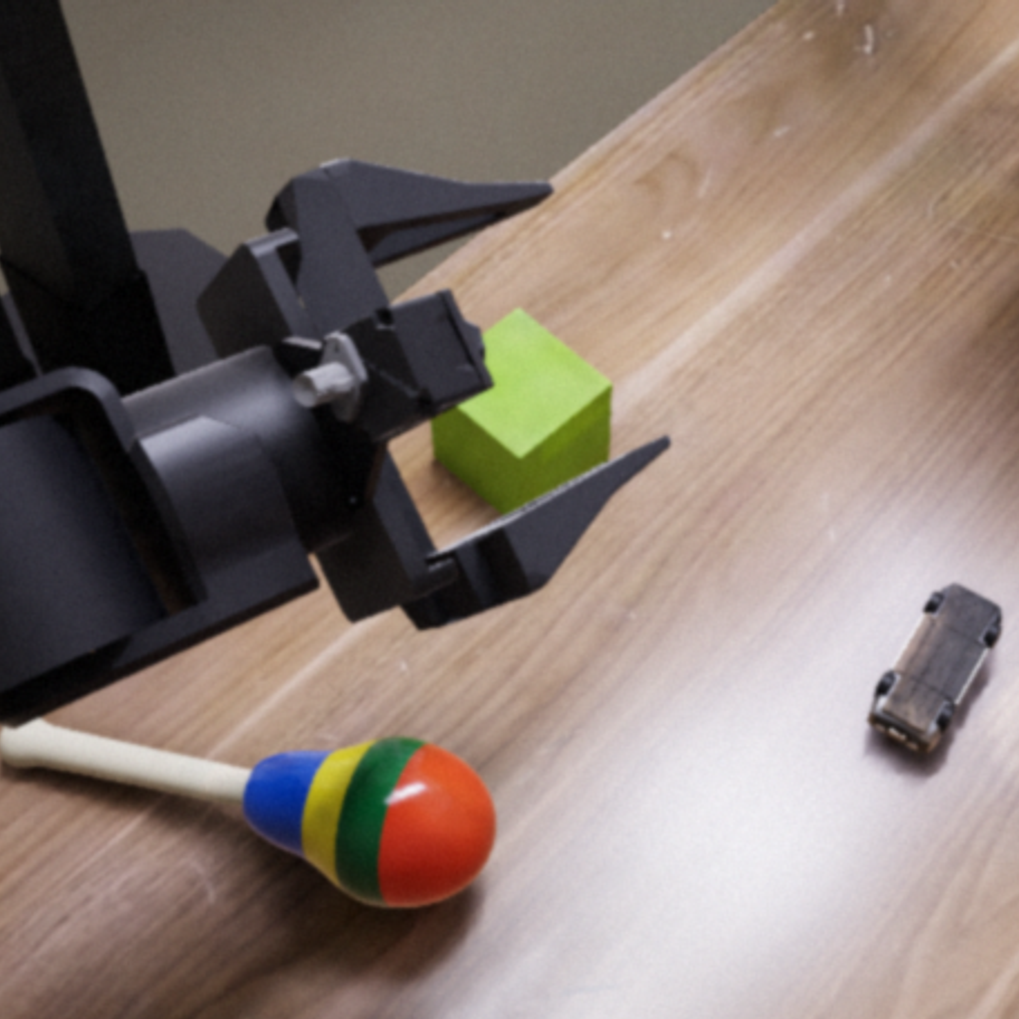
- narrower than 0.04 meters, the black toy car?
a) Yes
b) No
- a
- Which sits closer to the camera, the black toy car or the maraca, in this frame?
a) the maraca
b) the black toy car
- a
